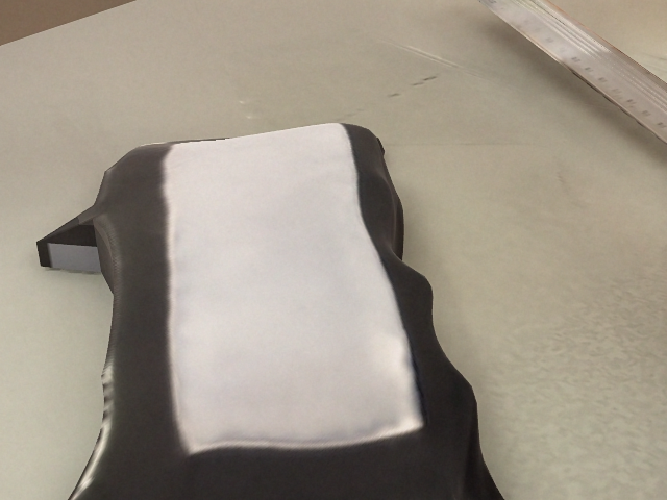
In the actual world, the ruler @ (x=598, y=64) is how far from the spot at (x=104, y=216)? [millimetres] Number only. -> 230
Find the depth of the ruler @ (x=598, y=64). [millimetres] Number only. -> 522
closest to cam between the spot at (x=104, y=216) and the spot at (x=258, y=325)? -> spot at (x=258, y=325)
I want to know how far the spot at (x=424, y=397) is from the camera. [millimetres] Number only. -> 325
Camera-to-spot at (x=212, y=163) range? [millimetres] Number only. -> 428
